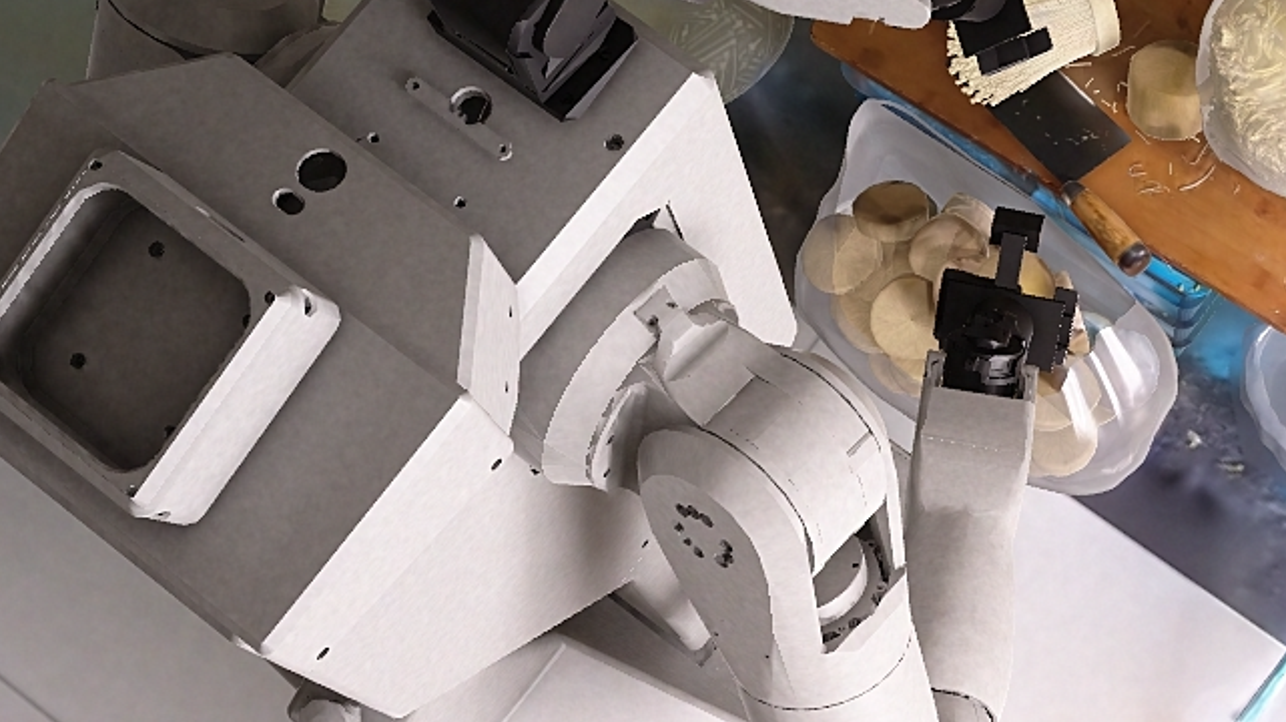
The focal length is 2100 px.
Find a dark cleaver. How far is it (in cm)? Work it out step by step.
Pixel: (1062, 127)
Opposite edges: (1061, 189), (1129, 134)
Size in the image = √((1129 - 1061)² + (189 - 134)²) = 87 px
Actual size ≈ 8.6 cm
Depth = focal length × actual size / size in the image = 2100 × 8.6 / 87 = 207.6 cm
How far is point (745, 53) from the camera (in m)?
2.18
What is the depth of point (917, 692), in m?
1.28
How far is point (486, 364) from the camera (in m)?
1.01
